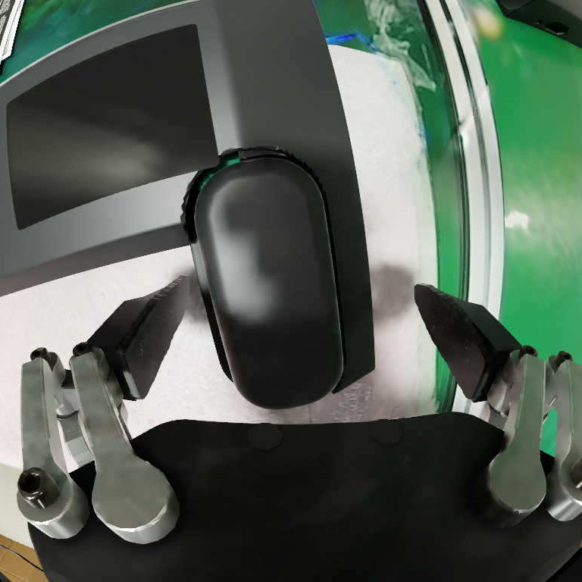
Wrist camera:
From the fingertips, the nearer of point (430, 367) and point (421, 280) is point (421, 280).
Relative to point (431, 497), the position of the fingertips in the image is higher.
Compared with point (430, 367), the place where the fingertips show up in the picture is higher.
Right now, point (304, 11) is 4.9 inches from the gripper tips.
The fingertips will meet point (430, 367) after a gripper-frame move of 4.0 inches right, 3.3 inches down and 1.3 inches forward.
